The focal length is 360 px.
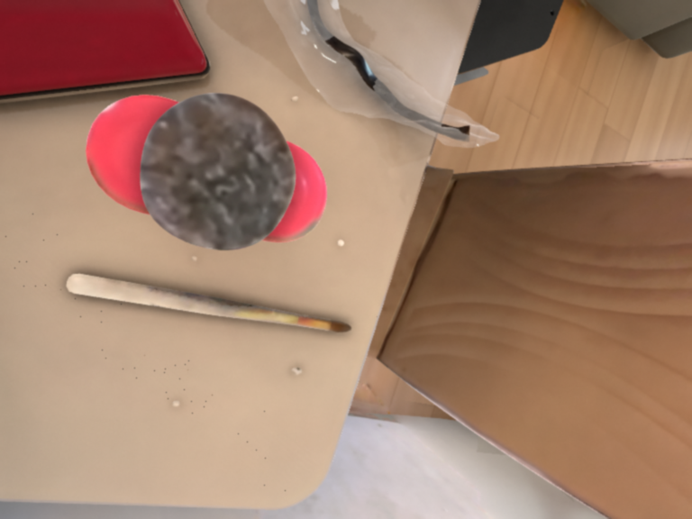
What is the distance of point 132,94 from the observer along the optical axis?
24.1 cm

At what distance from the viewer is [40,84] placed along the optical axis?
20.8 cm

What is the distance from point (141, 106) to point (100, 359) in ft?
0.63

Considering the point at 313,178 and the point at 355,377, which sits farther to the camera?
the point at 355,377

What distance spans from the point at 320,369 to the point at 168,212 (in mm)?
209

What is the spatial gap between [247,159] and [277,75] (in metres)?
0.15

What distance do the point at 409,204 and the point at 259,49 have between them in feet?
0.57

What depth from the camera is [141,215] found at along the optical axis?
25.1cm

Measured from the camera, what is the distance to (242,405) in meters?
0.29

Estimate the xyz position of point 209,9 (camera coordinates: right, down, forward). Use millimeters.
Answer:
(-96, -175, 251)

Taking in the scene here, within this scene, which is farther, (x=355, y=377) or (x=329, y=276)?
(x=355, y=377)

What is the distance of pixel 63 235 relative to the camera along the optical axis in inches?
9.29

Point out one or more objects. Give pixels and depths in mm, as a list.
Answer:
- mottled gray disc (247, 183): 156 mm
- thin paintbrush (154, 294): 250 mm
- dark cord (332, 47): 269 mm

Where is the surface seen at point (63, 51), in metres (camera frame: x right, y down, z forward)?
(-0.162, -0.119, 0.205)

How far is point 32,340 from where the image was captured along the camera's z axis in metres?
0.24

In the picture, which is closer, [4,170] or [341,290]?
[4,170]

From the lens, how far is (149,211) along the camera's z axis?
0.474ft

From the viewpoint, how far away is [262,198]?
159 mm
